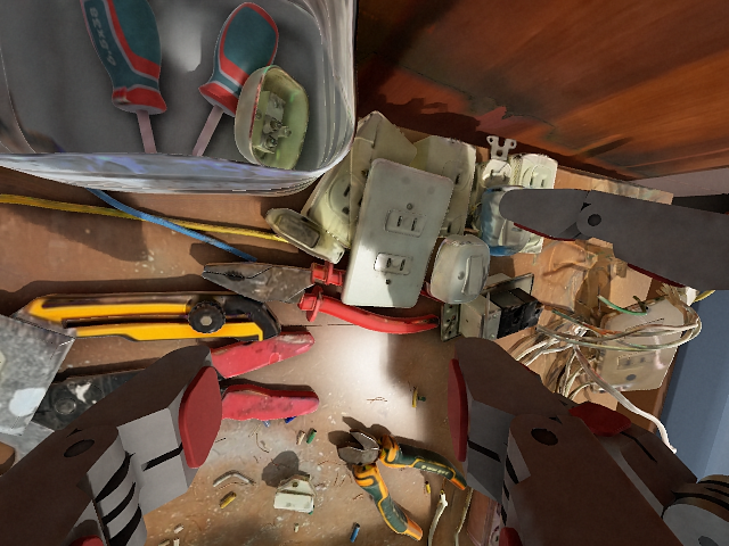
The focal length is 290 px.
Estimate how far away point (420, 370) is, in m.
0.299
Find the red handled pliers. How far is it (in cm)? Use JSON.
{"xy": [238, 276], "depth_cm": 20.7}
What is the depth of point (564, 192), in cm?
15.7
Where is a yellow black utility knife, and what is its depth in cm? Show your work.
Pixel: (215, 308)
Opposite edges: (144, 292), (145, 341)
Apparent size = √((145 - 144)² + (341 - 292)²) = 49 px
Actual size ≈ 3.2 cm
Distance from the camera = focal length · actual size / apparent size = 290 · 3.2 / 49 = 18.9 cm
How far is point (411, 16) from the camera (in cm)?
20.4
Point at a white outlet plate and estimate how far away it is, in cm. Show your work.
Pixel: (370, 276)
Opposite edges: (379, 305), (413, 168)
Apparent size = √((413 - 379)² + (305 - 168)²) = 141 px
Actual size ≈ 11.1 cm
Distance from the camera = focal length · actual size / apparent size = 290 · 11.1 / 141 = 22.8 cm
